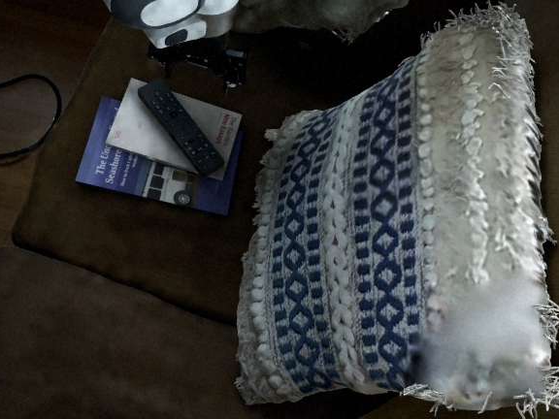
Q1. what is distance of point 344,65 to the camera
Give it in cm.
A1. Estimated at 107.0 centimeters.

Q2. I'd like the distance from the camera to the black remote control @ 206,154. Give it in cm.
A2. About 90.0 centimeters.

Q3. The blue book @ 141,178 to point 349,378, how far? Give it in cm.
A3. I get 43.4 centimeters.

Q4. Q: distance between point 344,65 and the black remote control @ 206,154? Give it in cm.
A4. About 34.3 centimeters, straight-line.

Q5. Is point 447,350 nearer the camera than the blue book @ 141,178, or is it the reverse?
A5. Point 447,350 is in front.

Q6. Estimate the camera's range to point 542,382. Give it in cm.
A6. It's roughly 54.7 centimeters from the lens.

